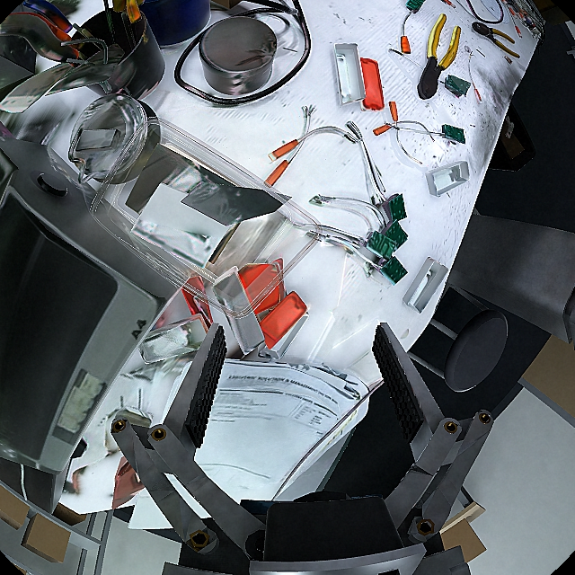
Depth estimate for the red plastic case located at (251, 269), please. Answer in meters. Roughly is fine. 0.26m
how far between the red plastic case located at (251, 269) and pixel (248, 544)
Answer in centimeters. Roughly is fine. 23cm
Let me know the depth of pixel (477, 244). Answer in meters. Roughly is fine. 0.43m
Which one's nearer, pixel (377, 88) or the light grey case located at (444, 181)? Pixel (377, 88)
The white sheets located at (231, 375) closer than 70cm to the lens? Yes
